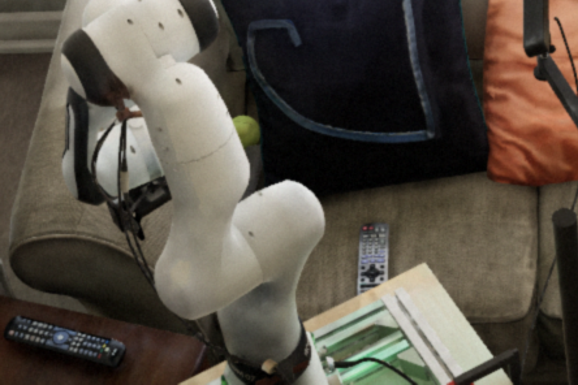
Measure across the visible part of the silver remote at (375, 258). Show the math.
Real size ≈ 4.9 cm
Edge pixels: (359, 258), (387, 259)
Apparent size = √((387 - 359)² + (259 - 258)²) = 28 px
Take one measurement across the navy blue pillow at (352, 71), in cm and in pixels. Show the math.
Real size ≈ 38.0 cm
Edge pixels: (251, 88), (467, 53)
Apparent size = √((467 - 251)² + (88 - 53)²) = 219 px
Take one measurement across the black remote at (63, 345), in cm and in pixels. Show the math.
Real size ≈ 4.9 cm
Edge pixels: (61, 356), (68, 327)
Apparent size = √((68 - 61)² + (356 - 327)²) = 30 px
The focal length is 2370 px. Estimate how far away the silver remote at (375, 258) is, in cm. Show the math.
Depth = focal length · real size / apparent size = 2370 · 4.9 / 28 = 414.8 cm
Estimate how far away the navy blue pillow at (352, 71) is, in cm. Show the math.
Depth = focal length · real size / apparent size = 2370 · 38.0 / 219 = 411.2 cm
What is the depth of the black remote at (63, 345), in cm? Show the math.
Depth = focal length · real size / apparent size = 2370 · 4.9 / 30 = 387.1 cm
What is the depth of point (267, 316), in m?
3.282
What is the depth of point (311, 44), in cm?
406.1
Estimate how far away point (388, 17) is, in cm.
405.4
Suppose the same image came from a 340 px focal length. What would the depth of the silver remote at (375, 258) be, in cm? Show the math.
Depth = focal length · real size / apparent size = 340 · 4.9 / 28 = 59.5 cm
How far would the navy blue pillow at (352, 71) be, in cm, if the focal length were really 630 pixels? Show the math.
Depth = focal length · real size / apparent size = 630 · 38.0 / 219 = 109.3 cm
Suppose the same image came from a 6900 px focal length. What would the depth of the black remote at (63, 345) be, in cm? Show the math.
Depth = focal length · real size / apparent size = 6900 · 4.9 / 30 = 1127.0 cm
